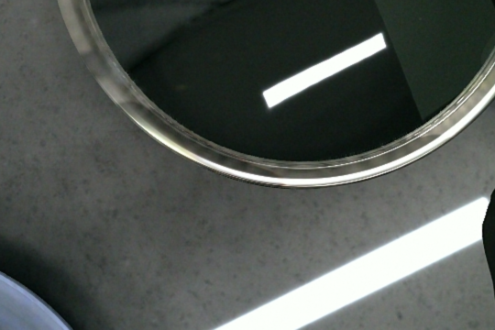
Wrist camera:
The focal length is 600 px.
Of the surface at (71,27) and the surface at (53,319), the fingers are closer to the surface at (71,27).
